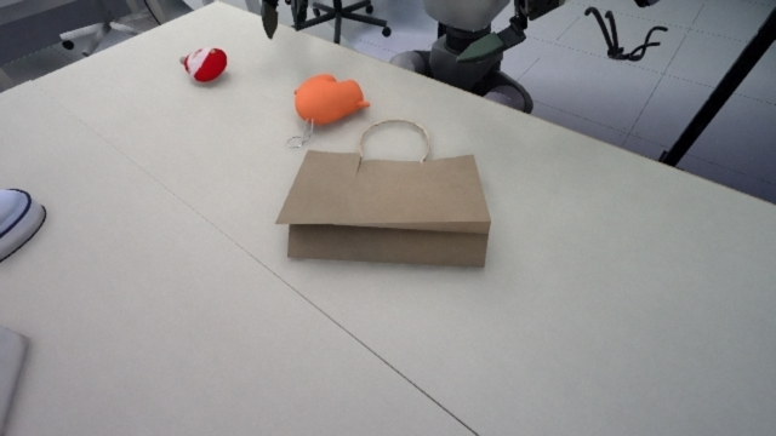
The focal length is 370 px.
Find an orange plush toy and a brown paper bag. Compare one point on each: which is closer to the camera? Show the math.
Orange plush toy: at (327, 101), depth ≈ 50.5 cm
Brown paper bag: at (426, 221), depth ≈ 34.4 cm
Compare the depths: 34.4 < 50.5
Closer: brown paper bag
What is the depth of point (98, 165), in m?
0.51
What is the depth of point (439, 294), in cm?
36.4
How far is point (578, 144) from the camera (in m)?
0.49
